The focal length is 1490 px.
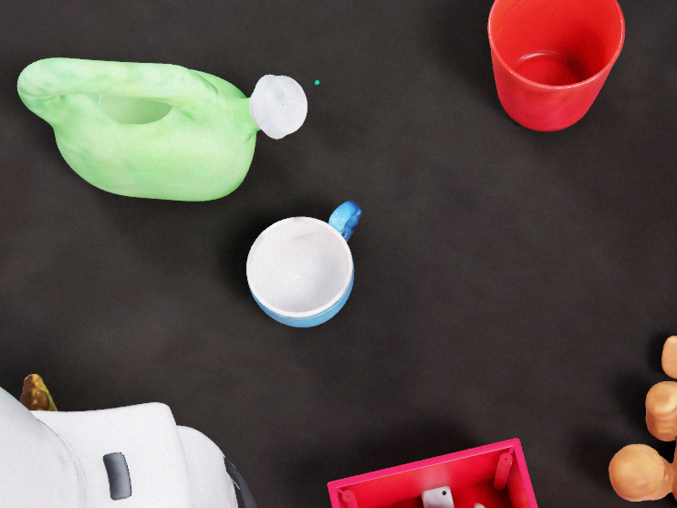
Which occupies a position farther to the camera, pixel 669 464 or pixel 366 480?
pixel 669 464

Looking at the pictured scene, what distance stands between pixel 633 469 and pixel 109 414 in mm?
281

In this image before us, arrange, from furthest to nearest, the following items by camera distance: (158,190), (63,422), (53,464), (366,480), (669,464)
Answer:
(158,190) → (669,464) → (366,480) → (63,422) → (53,464)

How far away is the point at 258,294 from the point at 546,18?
0.245 meters

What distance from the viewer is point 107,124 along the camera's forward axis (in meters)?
0.841

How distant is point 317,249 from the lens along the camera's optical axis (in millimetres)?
874

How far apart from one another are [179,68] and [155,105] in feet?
0.367

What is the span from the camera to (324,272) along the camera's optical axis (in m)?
0.882

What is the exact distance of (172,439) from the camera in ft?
2.244

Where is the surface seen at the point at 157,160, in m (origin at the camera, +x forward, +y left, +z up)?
(0.846, 0.103, 0.053)

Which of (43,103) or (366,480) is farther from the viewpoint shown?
(43,103)

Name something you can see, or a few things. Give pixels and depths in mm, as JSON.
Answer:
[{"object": "lumpy orange-brown toy", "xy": [638, 470], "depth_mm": 783}, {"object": "red container", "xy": [559, 78], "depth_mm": 921}, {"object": "blue cup", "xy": [308, 256], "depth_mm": 881}, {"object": "green watering can", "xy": [171, 139], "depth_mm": 839}]

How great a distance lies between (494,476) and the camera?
0.836 meters

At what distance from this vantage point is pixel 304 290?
88.4 centimetres

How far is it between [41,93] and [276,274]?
0.563ft

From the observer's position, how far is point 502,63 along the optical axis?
2.740ft

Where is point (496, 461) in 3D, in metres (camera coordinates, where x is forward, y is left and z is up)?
(0.797, -0.084, -0.110)

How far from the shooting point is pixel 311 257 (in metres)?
0.881
